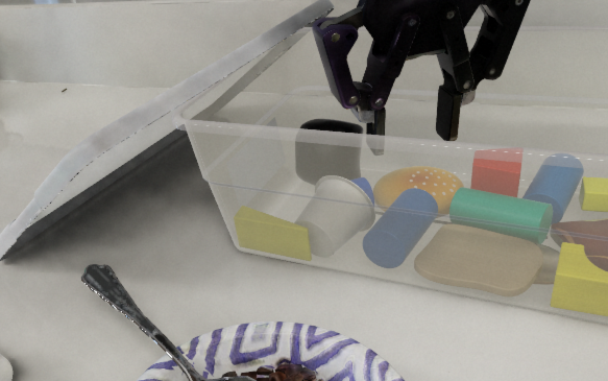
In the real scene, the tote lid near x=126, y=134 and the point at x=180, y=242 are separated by 0.142 m, point to point.
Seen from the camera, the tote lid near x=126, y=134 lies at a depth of 0.367 m.
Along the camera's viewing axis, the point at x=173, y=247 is 0.480 m out.
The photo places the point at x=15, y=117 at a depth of 0.775 m.
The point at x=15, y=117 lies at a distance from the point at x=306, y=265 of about 0.526 m.
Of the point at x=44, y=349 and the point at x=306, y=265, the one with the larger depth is the point at x=306, y=265.
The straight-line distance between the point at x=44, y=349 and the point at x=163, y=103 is 0.182 m.
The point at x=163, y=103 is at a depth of 0.396 m.
